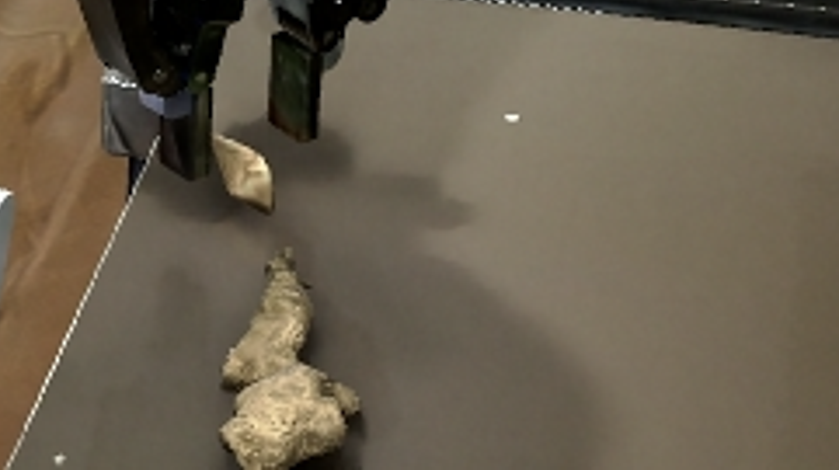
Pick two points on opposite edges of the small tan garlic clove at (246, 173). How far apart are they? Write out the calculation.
True size ≈ 2.6 cm
Edges: (236, 142), (259, 212)
Size in pixels = √((259 - 236)² + (212 - 142)²) = 74 px
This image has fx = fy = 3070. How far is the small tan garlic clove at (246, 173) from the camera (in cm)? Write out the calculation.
Distance = focal length · true size / size in pixels = 3070 · 2.6 / 74 = 107.9 cm
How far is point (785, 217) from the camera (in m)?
1.103
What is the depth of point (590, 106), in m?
1.172
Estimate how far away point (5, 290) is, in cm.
269.1
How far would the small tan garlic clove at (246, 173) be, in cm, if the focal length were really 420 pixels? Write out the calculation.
Distance = focal length · true size / size in pixels = 420 · 2.6 / 74 = 14.8 cm
